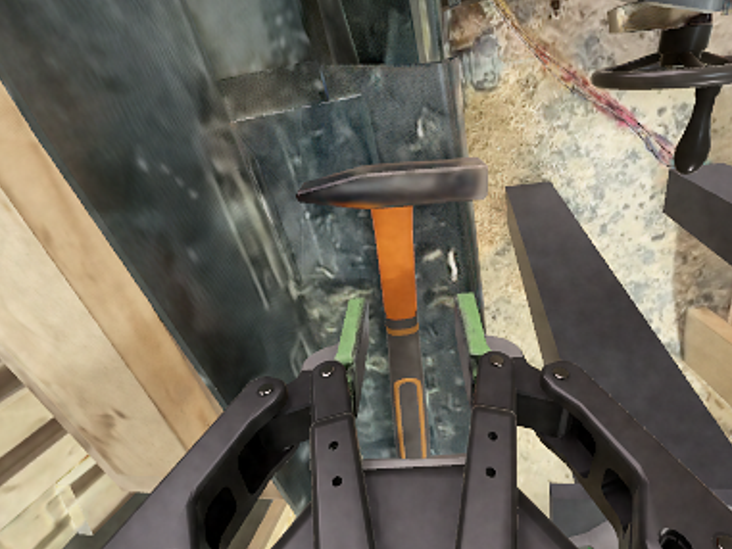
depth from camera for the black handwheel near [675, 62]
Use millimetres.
Roughly 317 mm from the viewpoint.

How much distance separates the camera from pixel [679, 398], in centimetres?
Roughly 37.4 cm.

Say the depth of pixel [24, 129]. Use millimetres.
The depth is 189 mm.

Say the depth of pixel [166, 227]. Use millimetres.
Maybe 157 mm.

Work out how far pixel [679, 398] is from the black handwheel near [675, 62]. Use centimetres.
Roughly 37.5 cm in a straight line.

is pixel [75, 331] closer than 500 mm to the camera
yes

